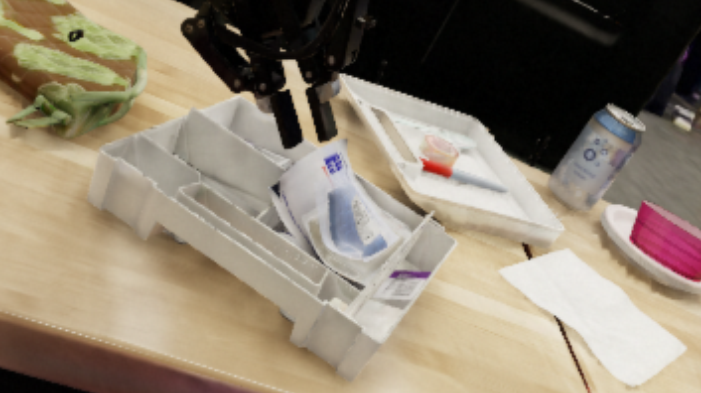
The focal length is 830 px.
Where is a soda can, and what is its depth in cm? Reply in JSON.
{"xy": [574, 183], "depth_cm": 100.0}
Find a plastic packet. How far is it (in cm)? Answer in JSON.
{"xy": [340, 209], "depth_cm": 58.3}
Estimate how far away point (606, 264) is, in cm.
94.0
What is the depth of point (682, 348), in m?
0.852
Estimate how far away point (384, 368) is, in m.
0.583
